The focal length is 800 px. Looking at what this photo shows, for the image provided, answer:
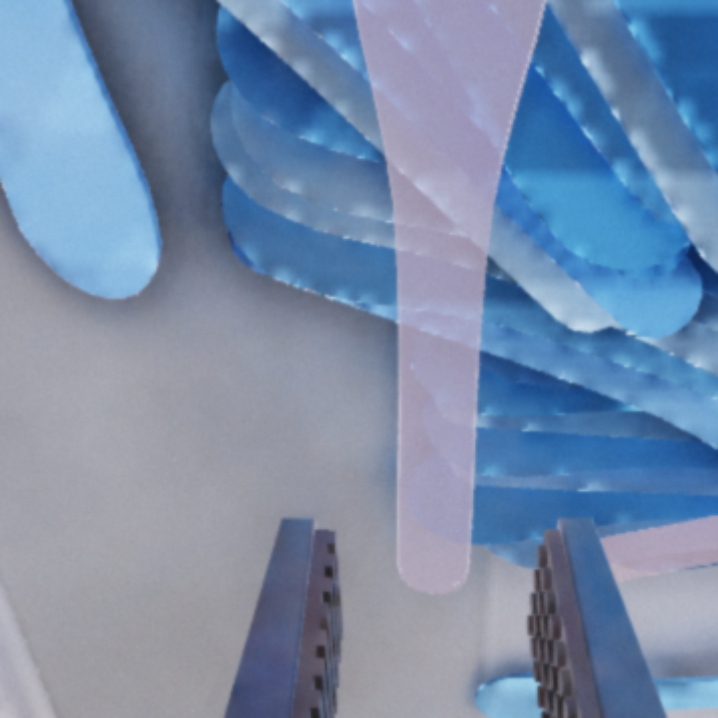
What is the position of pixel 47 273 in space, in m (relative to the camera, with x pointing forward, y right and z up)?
(0.129, -0.049, 0.013)

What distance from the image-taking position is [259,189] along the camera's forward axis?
122 mm

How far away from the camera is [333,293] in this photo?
0.127 m

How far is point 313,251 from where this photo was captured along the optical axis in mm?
125

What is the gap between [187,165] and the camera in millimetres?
129

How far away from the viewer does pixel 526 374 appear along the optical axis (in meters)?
0.147

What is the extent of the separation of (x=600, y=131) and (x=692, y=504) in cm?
8.5

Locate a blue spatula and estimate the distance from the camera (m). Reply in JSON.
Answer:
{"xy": [73, 123], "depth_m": 0.108}

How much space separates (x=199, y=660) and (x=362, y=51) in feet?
0.453

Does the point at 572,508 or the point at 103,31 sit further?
the point at 572,508

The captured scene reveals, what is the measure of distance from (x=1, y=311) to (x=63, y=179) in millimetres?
28

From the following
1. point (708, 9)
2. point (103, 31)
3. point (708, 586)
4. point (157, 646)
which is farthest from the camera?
point (708, 586)

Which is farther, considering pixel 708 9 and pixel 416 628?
pixel 416 628

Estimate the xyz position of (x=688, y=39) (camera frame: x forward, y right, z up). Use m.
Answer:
(0.091, 0.037, 0.036)

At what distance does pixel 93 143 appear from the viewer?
10.9 cm

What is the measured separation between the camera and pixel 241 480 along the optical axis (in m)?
0.161

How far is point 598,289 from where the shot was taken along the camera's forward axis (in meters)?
0.111

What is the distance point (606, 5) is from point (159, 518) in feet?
0.389
